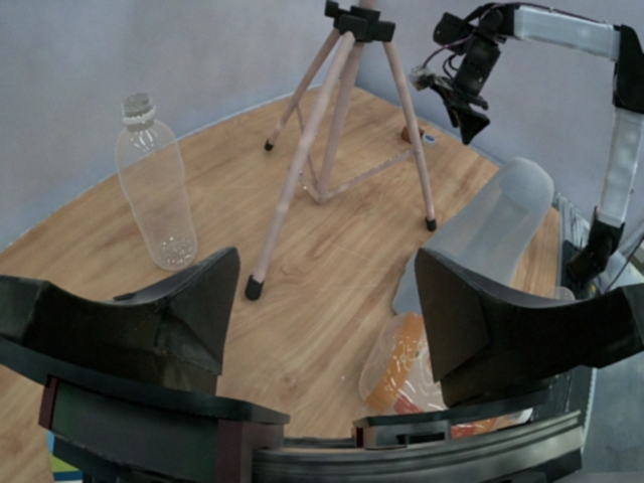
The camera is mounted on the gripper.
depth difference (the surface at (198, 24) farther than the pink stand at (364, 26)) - 16.1 cm
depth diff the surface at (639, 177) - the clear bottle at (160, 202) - 22.6 cm
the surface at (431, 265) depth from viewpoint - 12.8 cm
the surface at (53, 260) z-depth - 30.0 cm
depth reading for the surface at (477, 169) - 62.1 cm
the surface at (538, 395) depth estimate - 6.7 cm
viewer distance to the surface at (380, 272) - 38.9 cm
